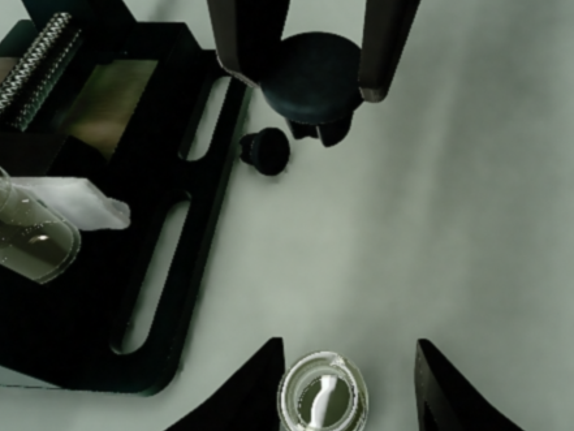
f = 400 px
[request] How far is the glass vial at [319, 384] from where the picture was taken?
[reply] It's about 0.117 m away.
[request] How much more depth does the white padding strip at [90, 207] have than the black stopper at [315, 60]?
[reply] 0.052 m farther.
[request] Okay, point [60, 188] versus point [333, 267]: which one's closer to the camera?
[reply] Point [60, 188].
